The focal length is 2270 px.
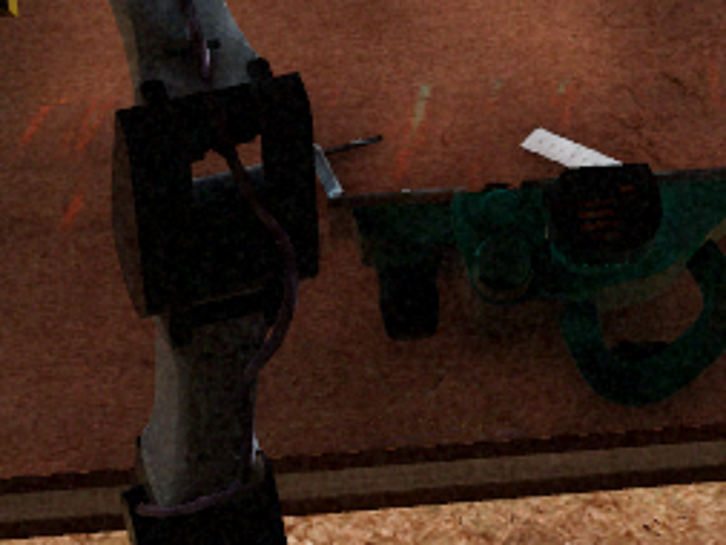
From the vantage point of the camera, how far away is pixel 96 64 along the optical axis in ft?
6.066

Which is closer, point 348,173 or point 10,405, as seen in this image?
point 10,405

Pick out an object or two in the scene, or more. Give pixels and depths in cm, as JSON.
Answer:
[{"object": "green electric planer", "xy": [586, 245], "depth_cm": 151.3}]

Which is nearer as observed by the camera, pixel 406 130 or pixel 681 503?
pixel 406 130

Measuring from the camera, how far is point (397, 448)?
1.552 metres

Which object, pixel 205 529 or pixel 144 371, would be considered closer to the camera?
pixel 205 529

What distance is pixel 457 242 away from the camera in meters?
1.562

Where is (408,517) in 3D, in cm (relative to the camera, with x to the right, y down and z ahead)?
(4.9, 26.3, 244.3)

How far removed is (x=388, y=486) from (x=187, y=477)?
80.2cm

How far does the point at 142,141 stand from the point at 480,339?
607mm

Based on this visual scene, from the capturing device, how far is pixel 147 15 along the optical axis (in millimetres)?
1102

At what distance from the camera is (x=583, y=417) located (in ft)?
5.166

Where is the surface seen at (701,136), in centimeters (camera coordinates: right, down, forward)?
(26.9, -10.8, 179.7)

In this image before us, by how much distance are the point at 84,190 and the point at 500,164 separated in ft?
1.053

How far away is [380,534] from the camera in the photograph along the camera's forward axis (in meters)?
2.425

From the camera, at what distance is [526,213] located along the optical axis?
156.3 cm

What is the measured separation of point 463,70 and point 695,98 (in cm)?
19.0

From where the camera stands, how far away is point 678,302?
65.45 inches
